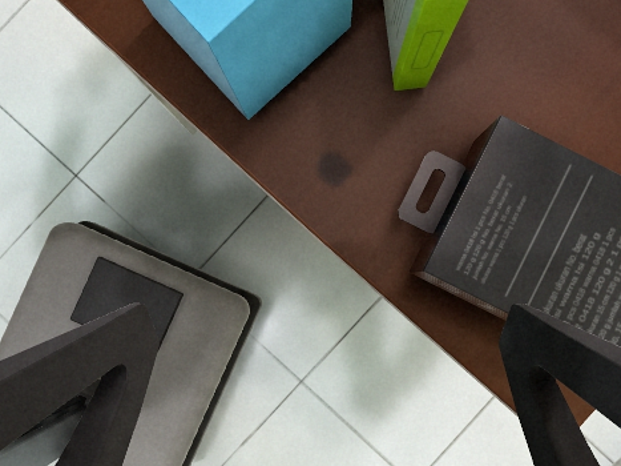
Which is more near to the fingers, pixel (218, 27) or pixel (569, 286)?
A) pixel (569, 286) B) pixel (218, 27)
B)
